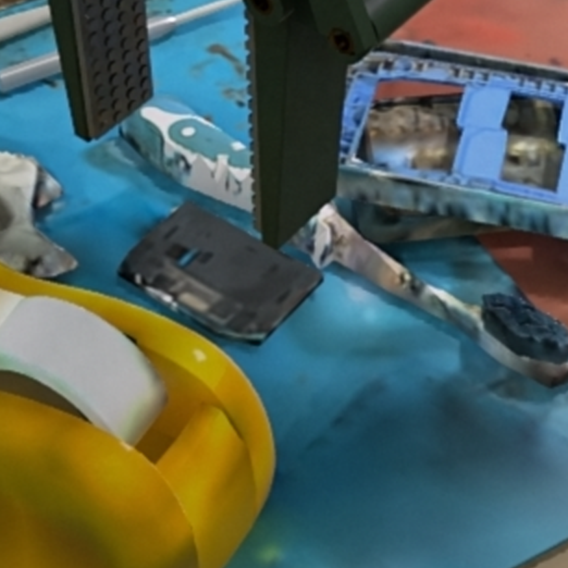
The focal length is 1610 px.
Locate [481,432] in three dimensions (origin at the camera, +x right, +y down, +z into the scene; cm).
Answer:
(4.9, 3.6, 39.9)

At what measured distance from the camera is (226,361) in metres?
0.358

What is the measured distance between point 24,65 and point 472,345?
16.4 cm

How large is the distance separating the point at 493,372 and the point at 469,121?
0.079m

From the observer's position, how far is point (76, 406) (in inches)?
13.33

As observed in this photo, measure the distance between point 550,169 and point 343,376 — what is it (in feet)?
0.302

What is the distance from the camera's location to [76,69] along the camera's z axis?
0.384 meters

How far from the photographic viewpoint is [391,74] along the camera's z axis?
468 mm

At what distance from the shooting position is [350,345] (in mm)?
418

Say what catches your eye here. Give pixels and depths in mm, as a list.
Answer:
- small white brush (39,19): 502 mm
- white teal toothbrush (507,332): 407 mm
- yellow tape dispenser (148,420): 353 mm

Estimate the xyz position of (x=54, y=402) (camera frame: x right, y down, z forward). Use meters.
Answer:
(-0.048, 0.025, 0.346)

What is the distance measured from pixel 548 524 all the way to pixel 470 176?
10.2cm

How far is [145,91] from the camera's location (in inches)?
16.02

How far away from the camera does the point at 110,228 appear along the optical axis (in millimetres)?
447

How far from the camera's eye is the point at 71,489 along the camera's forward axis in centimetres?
33.7
